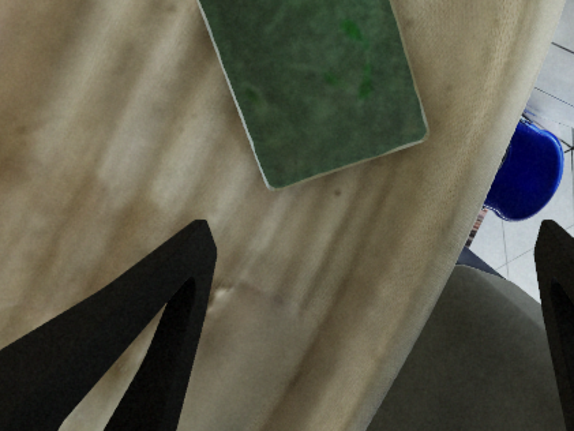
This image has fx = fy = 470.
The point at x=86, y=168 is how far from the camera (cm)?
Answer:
Its depth is about 24.0 centimeters.
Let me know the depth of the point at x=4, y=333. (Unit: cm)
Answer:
The depth is 26.5 centimeters.
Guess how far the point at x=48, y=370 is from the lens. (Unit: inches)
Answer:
3.5 inches, roughly.
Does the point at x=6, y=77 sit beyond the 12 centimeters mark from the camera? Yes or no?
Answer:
Yes.
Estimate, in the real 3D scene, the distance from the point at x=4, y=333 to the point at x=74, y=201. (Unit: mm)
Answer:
Somewhere around 70 millimeters.
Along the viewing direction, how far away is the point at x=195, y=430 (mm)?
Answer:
Around 272 millimeters.
